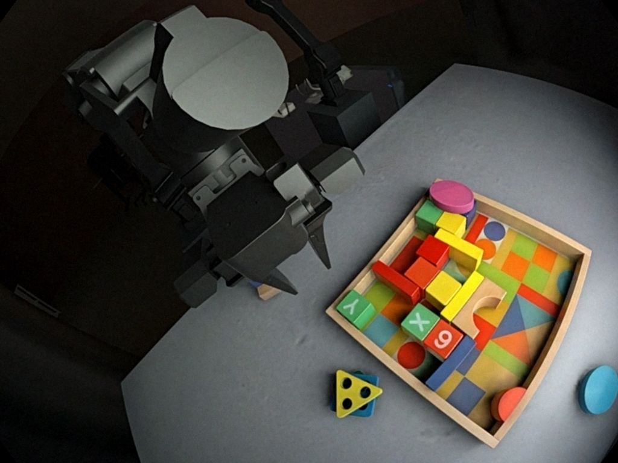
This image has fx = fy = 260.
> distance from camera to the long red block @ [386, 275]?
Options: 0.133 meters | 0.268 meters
0.268 meters
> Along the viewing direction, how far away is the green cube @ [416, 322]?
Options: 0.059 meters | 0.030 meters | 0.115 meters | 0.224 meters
0.224 meters
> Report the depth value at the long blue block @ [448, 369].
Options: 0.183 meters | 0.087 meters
0.183 meters
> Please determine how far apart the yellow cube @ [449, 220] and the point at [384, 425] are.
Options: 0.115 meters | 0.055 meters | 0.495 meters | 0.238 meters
0.238 meters
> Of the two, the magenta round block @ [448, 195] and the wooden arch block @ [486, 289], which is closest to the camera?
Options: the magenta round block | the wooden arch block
the wooden arch block
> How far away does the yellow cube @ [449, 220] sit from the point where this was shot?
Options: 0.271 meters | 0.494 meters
0.271 meters
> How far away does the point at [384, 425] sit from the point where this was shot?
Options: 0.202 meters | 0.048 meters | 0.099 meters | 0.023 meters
0.202 meters
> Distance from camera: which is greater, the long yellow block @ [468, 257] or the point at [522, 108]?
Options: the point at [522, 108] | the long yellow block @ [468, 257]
the point at [522, 108]
